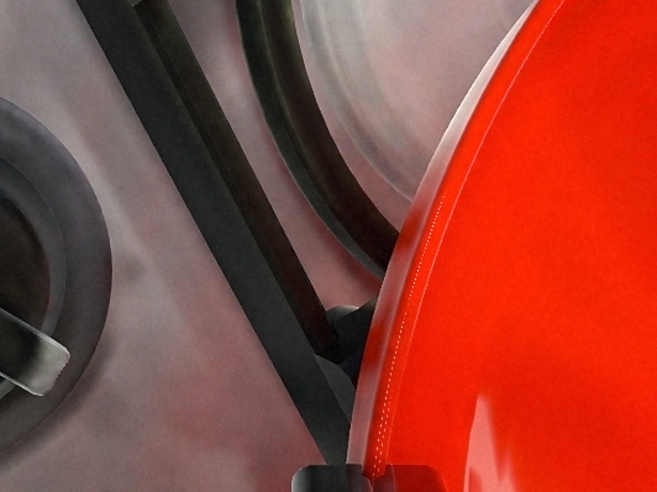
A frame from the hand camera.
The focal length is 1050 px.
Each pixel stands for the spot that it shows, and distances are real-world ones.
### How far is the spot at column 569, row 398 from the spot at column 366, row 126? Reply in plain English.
Just about 4.9 cm.

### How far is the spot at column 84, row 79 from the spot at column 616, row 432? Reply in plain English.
Just about 8.6 cm.

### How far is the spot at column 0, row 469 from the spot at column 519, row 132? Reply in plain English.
Just about 7.9 cm.

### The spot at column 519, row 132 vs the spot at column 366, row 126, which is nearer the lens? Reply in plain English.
The nearer one is the spot at column 519, row 132.

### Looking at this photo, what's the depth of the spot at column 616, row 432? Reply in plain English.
Close to 14.4 cm.

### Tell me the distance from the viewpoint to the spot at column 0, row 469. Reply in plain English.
Estimated at 13.4 cm.

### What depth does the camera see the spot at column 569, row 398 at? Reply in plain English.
14.0 cm, roughly.

